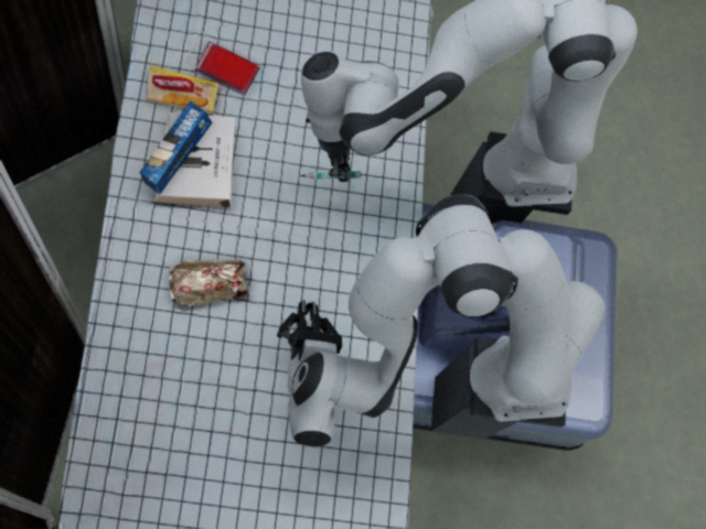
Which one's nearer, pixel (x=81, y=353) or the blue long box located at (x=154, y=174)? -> The blue long box located at (x=154, y=174).
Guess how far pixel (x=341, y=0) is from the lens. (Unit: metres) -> 2.33 metres.
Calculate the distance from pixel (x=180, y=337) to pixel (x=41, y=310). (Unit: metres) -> 0.29 metres.
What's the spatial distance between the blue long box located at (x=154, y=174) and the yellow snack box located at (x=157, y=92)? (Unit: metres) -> 0.25 metres.
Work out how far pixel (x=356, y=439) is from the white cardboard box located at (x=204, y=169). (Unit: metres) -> 0.67 metres.
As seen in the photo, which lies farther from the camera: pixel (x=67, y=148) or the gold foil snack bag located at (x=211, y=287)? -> Pixel (x=67, y=148).
